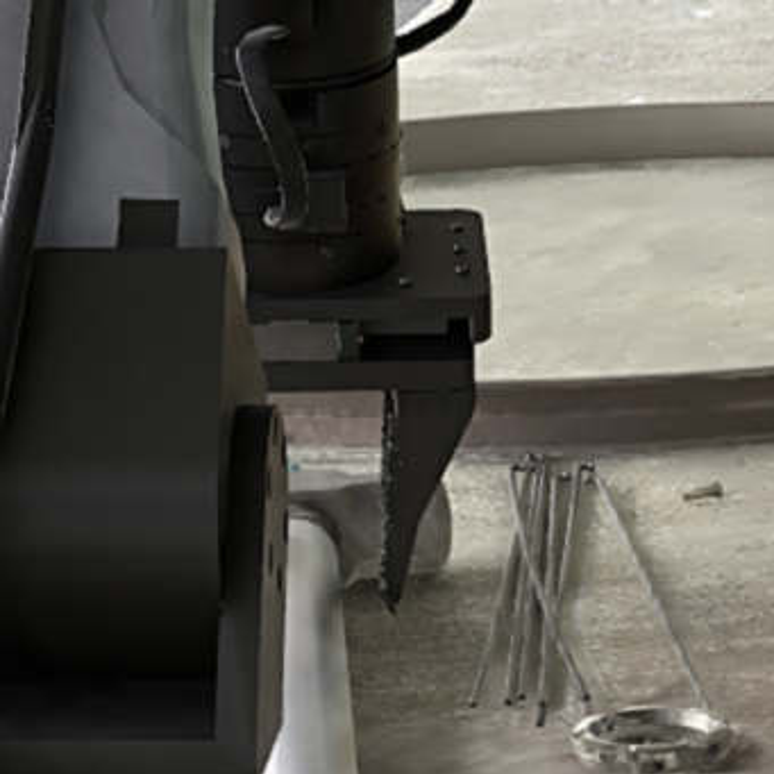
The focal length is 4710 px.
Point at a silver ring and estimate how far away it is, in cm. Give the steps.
Pixel: (636, 752)
Opposite edges: (571, 741), (734, 741)
Size in pixels = 734 - 571 = 163 px
Actual size: about 3.9 cm
Distance = focal length * actual size / size in pixels = 4710 * 3.9 / 163 = 112.7 cm
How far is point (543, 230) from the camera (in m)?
1.868
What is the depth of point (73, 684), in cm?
82.3
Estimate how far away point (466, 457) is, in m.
1.468
